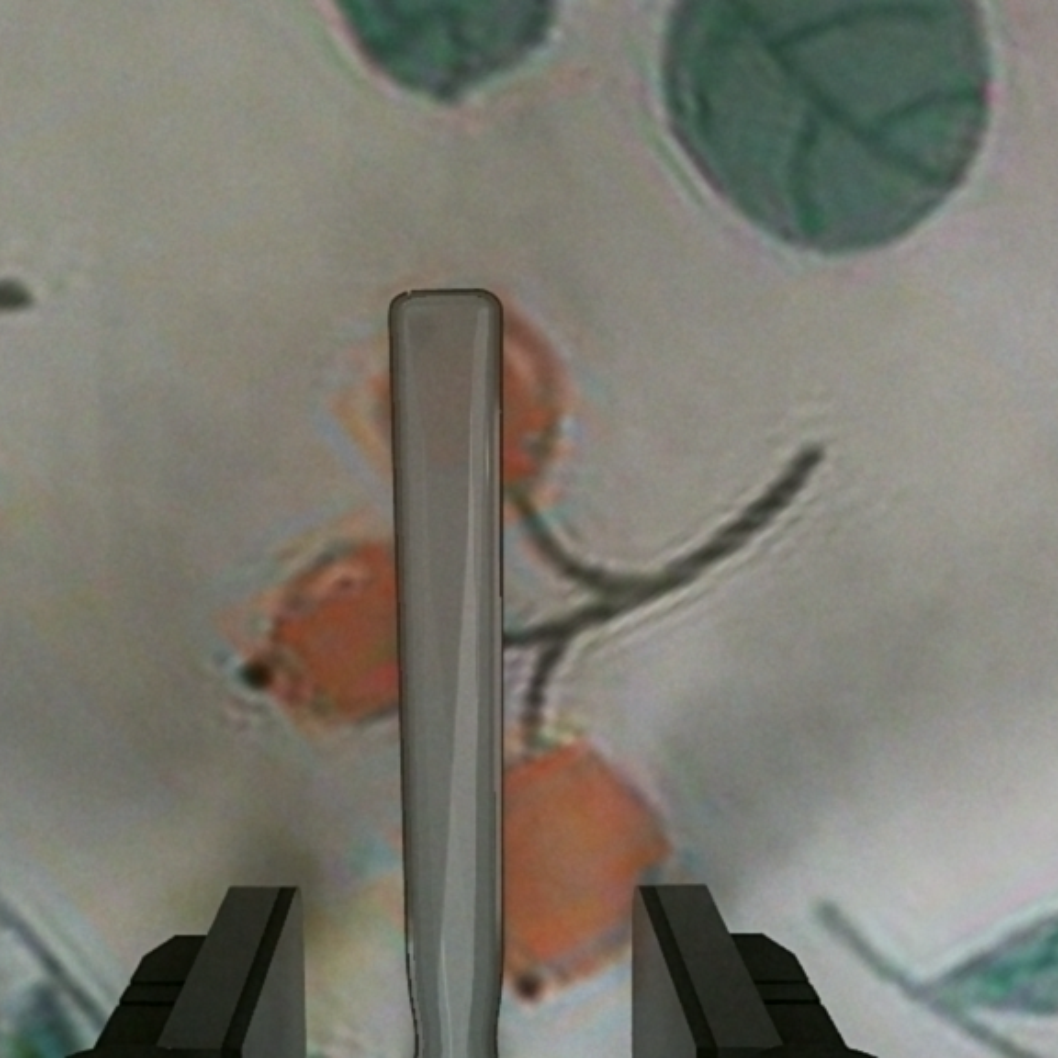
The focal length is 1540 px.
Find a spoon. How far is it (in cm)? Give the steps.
Position in the image: (436, 476)
Edge pixels: (398, 673), (502, 673)
Size in the image = 502 - 398 = 104 px
Actual size ≈ 1.1 cm
Depth = focal length · actual size / size in the image = 1540 · 1.1 / 104 = 16.3 cm
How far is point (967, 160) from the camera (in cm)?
16.0
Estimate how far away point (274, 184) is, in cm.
16.1
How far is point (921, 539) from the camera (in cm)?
16.5
